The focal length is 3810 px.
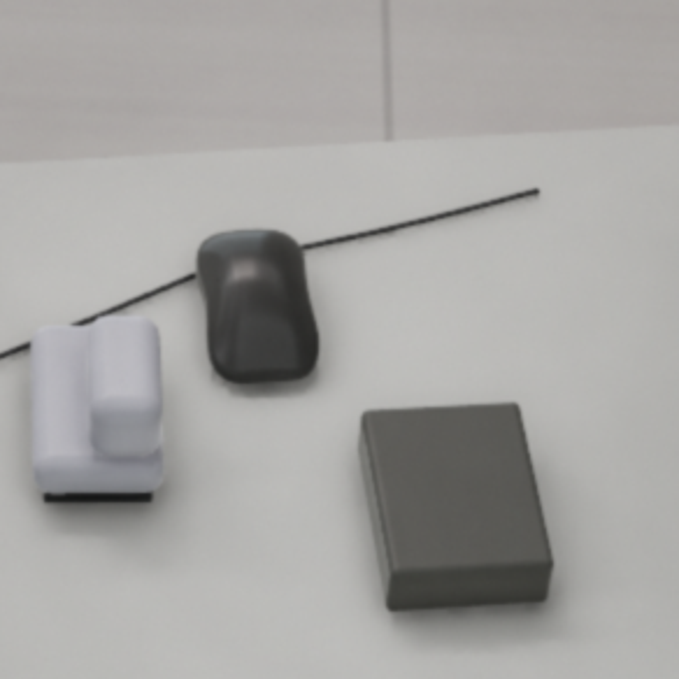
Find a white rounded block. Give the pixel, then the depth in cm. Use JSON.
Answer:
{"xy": [75, 366], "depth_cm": 212.8}

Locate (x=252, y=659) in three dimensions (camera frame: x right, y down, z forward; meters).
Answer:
(-0.047, 0.171, 2.040)

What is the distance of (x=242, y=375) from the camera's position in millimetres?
2164

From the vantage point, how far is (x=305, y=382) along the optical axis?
7.149 feet

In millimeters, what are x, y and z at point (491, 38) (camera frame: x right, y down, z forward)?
(138, -273, 3454)

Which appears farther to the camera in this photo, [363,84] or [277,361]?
[363,84]

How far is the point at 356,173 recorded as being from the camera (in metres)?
2.298

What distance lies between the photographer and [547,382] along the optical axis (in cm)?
219.2

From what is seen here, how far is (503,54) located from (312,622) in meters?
1.449

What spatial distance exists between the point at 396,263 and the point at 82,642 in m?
0.340

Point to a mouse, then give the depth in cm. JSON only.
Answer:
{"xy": [277, 342], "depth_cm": 216.8}

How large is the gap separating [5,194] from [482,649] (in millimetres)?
429

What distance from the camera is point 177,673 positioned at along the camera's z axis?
2030mm

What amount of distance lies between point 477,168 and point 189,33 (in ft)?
3.789

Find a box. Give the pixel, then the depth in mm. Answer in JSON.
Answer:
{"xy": [470, 470], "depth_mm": 2095}

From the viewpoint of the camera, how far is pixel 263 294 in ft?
7.138

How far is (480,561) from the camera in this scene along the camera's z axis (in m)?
2.051

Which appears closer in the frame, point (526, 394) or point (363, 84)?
point (526, 394)

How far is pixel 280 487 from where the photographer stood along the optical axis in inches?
83.62
